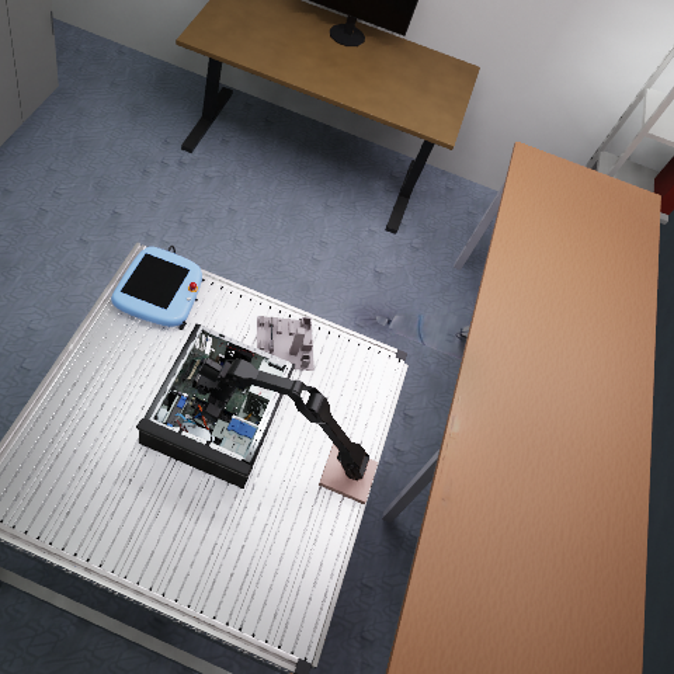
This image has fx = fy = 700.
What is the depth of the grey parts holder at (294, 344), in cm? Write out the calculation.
True size ≈ 21.1 cm
Edge pixels: (257, 343), (313, 343)
Apparent size = 313 − 257 = 56 px
Distance = focal length × true size / apparent size = 700 × 21.1 / 56 = 263.8 cm
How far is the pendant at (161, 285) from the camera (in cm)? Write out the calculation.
True size ≈ 27.9 cm
Edge pixels: (127, 268), (193, 301)
Apparent size = √((193 − 127)² + (301 − 268)²) = 74 px
Distance = focal length × true size / apparent size = 700 × 27.9 / 74 = 263.9 cm
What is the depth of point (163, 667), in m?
2.599
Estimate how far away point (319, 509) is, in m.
2.227
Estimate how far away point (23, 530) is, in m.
2.040
